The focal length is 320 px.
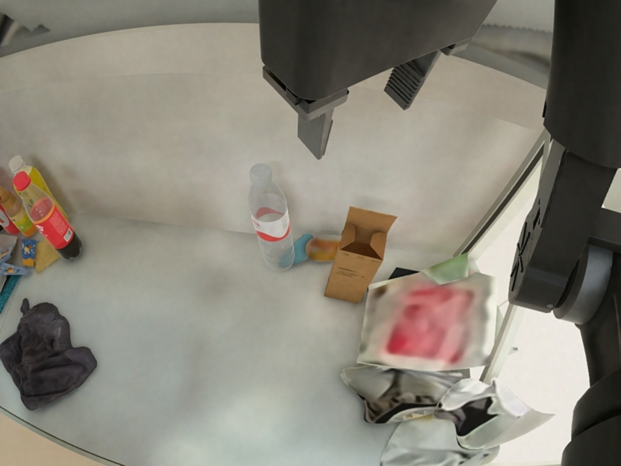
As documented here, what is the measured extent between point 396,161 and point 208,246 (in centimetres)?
38.2

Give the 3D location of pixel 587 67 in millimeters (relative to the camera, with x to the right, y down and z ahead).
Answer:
(112, -67, 82)

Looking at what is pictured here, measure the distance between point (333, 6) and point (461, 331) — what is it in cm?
52.8

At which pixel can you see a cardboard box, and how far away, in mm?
(371, 226), 458 mm

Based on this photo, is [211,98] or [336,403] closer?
[211,98]

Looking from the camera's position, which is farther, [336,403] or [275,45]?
[336,403]

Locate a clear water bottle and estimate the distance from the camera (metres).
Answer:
(268, 231), 0.481 metres

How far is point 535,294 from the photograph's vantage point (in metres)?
0.177

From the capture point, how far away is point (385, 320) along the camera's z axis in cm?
48.9

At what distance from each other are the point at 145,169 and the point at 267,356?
38.0cm

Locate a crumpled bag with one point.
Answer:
(500, 417)

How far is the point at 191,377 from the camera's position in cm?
45.4

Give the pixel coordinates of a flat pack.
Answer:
(395, 339)

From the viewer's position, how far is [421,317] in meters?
0.496

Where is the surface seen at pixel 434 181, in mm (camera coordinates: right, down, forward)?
(198, -83, 479)

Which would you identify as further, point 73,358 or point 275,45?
point 73,358

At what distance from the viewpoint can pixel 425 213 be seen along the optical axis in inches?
21.46

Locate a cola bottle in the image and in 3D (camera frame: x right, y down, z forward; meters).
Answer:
[43, 218], at (-0.476, -0.025, 0.430)

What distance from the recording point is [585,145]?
0.102 meters

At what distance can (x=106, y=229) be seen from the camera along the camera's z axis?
59.6 cm

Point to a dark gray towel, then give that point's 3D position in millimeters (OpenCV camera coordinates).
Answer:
(40,339), at (-496, 196, 416)

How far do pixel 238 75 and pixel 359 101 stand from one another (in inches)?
6.18

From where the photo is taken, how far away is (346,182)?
1.640 ft
